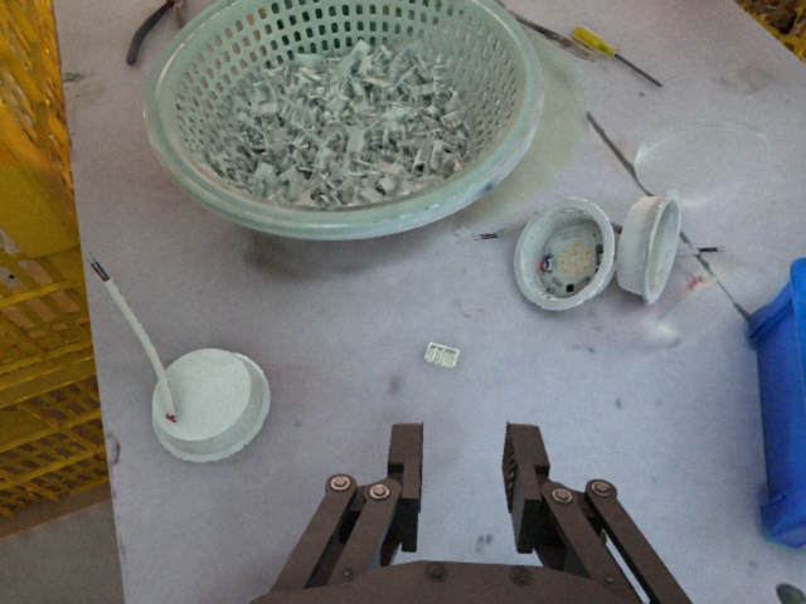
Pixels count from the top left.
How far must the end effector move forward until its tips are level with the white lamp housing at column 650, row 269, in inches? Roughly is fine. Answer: Roughly 10 in
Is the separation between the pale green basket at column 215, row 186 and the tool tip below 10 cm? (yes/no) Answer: No
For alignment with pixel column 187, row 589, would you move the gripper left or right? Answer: Left
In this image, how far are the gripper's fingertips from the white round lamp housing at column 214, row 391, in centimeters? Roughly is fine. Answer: Roughly 23 cm
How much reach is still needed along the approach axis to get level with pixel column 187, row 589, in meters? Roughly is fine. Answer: Roughly 0.08 m
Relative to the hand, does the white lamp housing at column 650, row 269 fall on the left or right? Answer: Right
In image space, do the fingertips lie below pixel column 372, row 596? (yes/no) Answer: No
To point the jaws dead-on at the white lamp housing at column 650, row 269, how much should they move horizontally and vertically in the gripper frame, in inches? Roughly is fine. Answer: Right 6 in, then down 2 in
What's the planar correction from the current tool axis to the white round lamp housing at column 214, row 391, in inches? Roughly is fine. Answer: Left 5 in, then down 4 in
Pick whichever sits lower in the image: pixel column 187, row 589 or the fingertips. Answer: Pixel column 187, row 589
